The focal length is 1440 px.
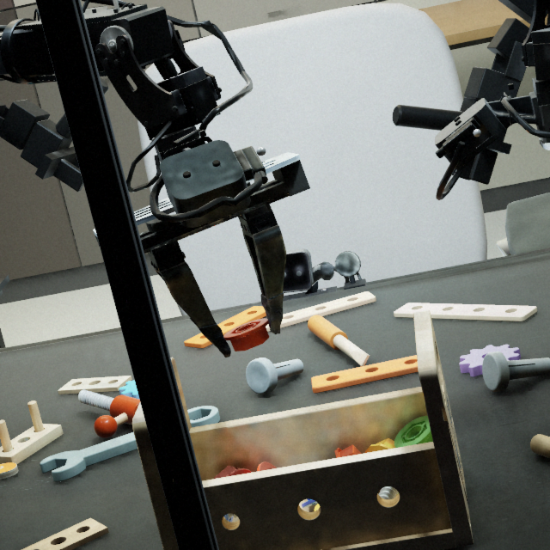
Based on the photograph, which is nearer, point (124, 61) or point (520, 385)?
point (124, 61)

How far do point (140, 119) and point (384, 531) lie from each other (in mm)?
322

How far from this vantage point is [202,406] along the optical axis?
1292 mm

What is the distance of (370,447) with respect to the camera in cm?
103.7

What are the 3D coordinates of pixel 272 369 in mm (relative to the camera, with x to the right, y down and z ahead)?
(-2, 86, 1305)

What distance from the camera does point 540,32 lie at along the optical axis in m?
1.02

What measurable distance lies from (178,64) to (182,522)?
0.33 meters

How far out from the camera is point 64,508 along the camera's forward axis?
1.16 m

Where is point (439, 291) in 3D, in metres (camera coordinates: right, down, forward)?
(0.173, 0.018, 1.506)

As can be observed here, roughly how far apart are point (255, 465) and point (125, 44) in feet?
1.07

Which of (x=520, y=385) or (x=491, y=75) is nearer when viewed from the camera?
(x=520, y=385)

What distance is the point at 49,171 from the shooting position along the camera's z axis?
66.07 inches

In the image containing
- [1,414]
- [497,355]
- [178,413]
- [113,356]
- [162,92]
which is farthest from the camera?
[113,356]

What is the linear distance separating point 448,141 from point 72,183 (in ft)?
2.46

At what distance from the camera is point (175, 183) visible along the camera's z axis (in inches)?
35.38

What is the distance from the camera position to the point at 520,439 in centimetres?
110.1

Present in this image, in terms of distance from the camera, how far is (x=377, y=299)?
1.53 metres
